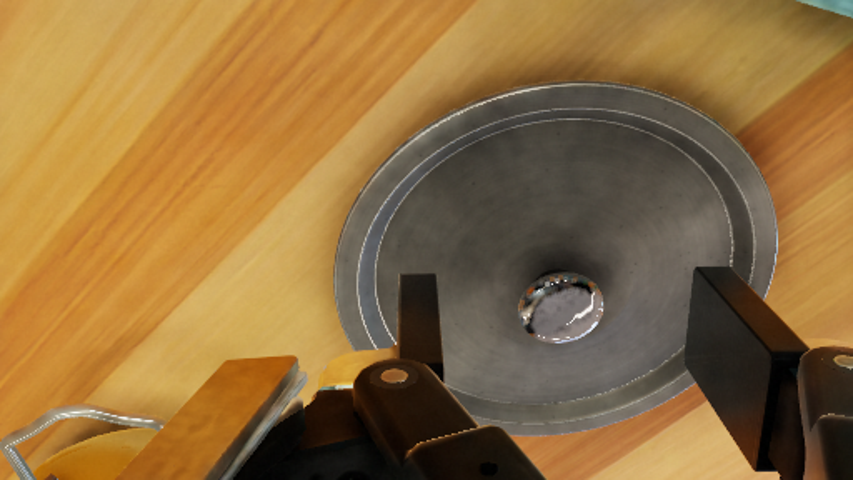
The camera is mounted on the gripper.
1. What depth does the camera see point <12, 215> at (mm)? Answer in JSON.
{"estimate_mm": 182}
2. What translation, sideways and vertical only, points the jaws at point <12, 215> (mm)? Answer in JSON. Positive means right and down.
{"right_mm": -114, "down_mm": -12}
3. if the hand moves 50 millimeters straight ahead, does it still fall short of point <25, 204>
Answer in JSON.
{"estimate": false}
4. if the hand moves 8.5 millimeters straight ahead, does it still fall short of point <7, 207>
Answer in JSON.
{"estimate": true}
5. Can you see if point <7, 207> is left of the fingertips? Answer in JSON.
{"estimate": true}
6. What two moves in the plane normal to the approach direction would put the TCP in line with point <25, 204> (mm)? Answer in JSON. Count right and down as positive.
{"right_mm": -110, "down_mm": -15}
